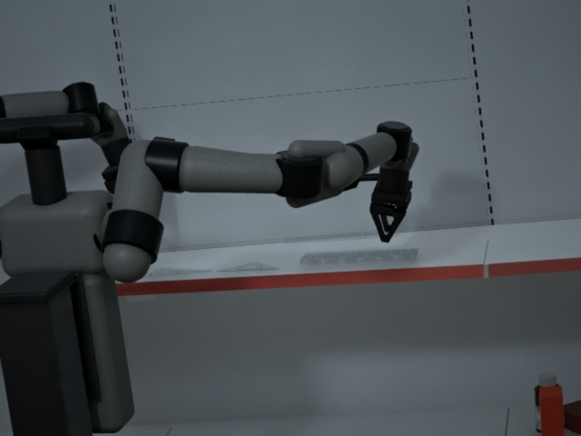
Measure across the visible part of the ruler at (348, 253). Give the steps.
Physical size: about 22.4 cm
Endpoints: (303, 255), (418, 251)
Size in pixels = sqrt((418 - 303)^2 + (255 - 251)^2) = 115 px
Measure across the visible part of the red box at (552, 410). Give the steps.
Physical size: about 4.4 cm
Endpoints: (540, 411), (563, 410)
Size in pixels = sqrt((563 - 540)^2 + (411 - 410)^2) = 23 px
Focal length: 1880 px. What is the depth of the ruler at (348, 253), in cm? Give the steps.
Distance from the camera = focal length * physical size / size in pixels = 1880 * 22.4 / 115 = 366.2 cm
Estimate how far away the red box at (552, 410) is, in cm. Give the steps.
Distance from the camera = focal length * physical size / size in pixels = 1880 * 4.4 / 23 = 359.7 cm
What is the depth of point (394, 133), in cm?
337.8
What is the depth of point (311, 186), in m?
3.169
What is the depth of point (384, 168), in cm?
350.9
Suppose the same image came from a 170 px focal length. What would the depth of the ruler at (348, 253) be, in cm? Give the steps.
Distance from the camera = focal length * physical size / size in pixels = 170 * 22.4 / 115 = 33.1 cm
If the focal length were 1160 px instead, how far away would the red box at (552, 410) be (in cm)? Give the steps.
Distance from the camera = focal length * physical size / size in pixels = 1160 * 4.4 / 23 = 221.9 cm
